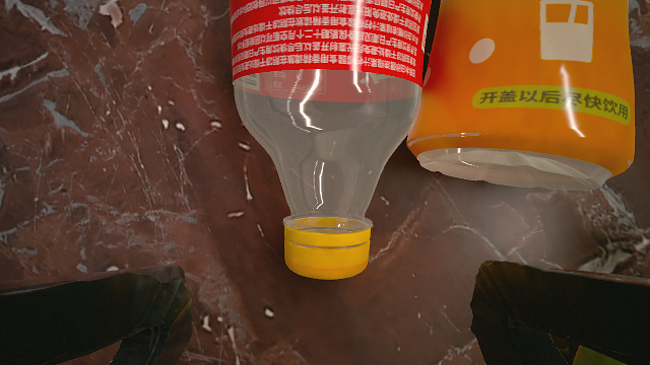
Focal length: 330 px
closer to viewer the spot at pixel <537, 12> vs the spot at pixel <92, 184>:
The spot at pixel <537, 12>
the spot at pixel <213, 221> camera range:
13.6 cm
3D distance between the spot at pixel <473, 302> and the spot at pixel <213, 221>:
10.0 cm
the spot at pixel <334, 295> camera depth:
13.8 cm
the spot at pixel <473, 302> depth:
7.6 cm
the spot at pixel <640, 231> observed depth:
14.3 cm
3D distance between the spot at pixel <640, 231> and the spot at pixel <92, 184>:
23.0 cm
